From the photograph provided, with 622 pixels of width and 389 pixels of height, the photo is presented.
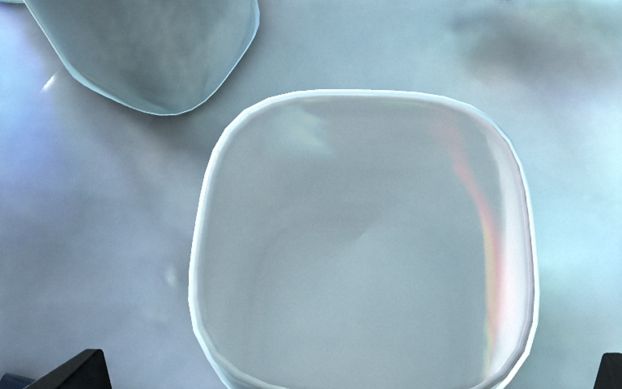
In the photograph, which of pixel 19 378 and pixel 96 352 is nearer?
pixel 96 352

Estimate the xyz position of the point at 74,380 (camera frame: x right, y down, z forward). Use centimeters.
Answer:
(-3.9, 3.1, 10.0)

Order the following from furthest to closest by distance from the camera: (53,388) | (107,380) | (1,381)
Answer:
(1,381) > (107,380) > (53,388)

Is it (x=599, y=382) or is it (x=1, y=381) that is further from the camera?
(x=1, y=381)

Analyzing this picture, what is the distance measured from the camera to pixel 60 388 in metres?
0.095

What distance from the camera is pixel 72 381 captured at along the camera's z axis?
0.326 ft

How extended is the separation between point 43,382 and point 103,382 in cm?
1.7

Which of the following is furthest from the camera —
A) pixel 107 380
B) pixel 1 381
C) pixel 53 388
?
pixel 1 381

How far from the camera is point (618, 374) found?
0.098 metres

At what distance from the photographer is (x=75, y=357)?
0.106 meters

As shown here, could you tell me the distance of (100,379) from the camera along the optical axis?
111 mm

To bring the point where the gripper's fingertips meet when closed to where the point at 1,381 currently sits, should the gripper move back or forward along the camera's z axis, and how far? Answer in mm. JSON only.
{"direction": "forward", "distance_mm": 88}

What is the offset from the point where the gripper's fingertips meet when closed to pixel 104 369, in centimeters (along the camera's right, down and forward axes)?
(-4.4, -0.1, 0.2)

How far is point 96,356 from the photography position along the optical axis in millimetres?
109

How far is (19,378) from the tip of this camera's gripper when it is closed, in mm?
138

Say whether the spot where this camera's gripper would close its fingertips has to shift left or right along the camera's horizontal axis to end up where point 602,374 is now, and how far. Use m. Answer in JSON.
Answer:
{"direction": "right", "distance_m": 0.044}

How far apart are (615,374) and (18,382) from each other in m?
0.179

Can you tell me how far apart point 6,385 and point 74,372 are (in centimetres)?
12.0

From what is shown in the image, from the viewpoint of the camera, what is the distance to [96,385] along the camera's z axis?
109 mm

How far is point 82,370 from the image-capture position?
0.103 metres

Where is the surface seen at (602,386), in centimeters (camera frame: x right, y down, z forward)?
(5.0, 3.3, 10.5)

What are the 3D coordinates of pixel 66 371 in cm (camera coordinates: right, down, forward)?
(-4.0, 2.9, 10.0)

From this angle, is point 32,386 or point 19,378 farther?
point 19,378

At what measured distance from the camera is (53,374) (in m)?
0.099
